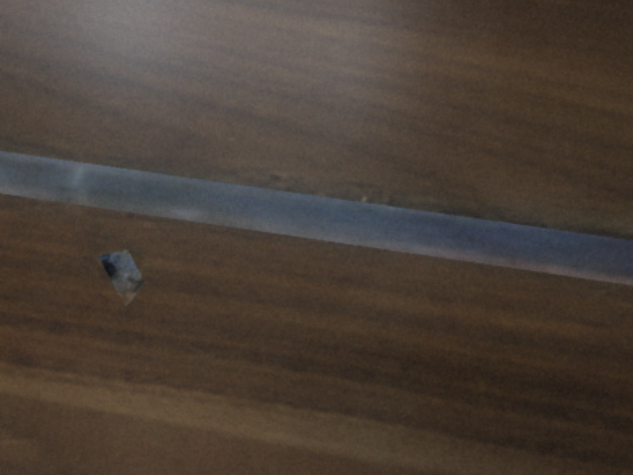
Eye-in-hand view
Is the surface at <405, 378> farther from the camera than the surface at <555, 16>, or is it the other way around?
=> surface at <555, 16>
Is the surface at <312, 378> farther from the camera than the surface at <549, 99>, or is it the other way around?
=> surface at <549, 99>
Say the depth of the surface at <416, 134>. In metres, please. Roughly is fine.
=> 0.31
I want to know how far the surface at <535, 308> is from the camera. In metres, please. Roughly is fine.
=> 0.28
